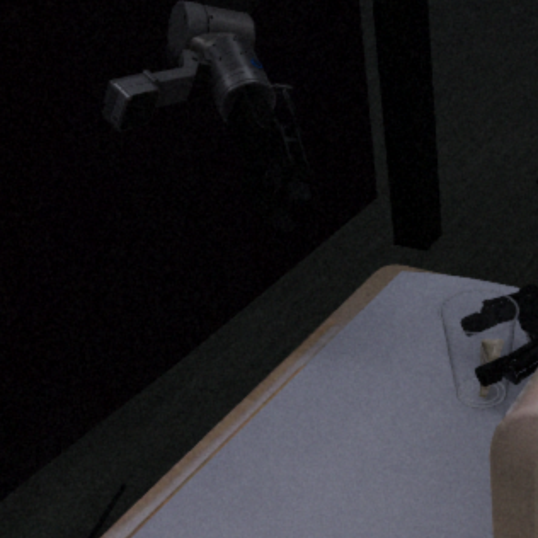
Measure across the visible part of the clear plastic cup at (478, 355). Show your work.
Physical size ≈ 10.9 cm
Endpoints: (478, 289), (478, 408)
Apparent size = 408 − 289 = 119 px
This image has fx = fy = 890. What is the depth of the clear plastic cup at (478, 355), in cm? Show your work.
Distance from the camera = focal length × physical size / apparent size = 890 × 10.9 / 119 = 81.5 cm
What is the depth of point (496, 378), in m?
0.772
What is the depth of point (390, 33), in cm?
218.4
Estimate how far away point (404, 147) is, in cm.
232.6
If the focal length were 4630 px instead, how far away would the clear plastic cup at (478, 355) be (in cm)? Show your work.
Distance from the camera = focal length × physical size / apparent size = 4630 × 10.9 / 119 = 424.1 cm
